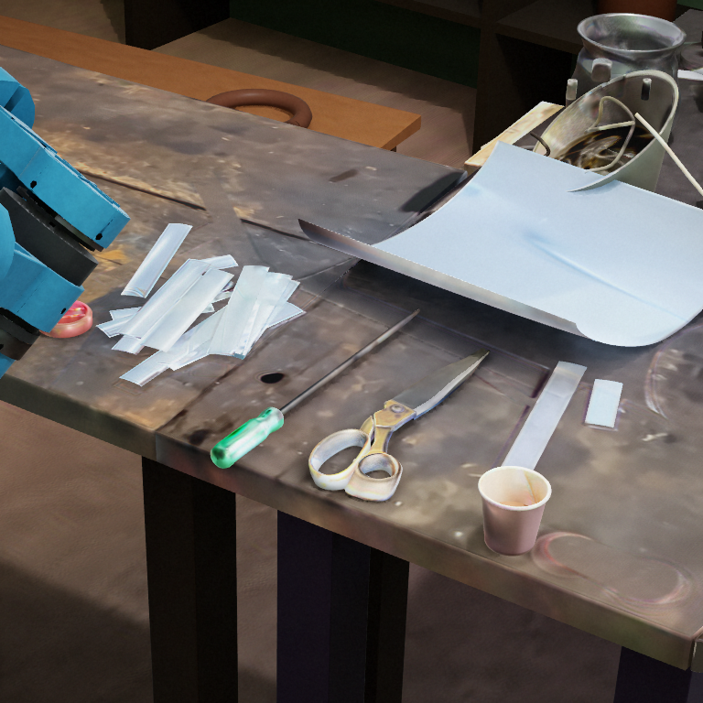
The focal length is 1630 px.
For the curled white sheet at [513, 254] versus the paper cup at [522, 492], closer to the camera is the paper cup.
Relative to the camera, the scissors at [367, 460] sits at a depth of 1.2 metres.
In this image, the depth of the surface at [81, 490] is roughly 2.8 metres.
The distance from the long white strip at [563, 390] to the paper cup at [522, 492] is 0.2 metres.
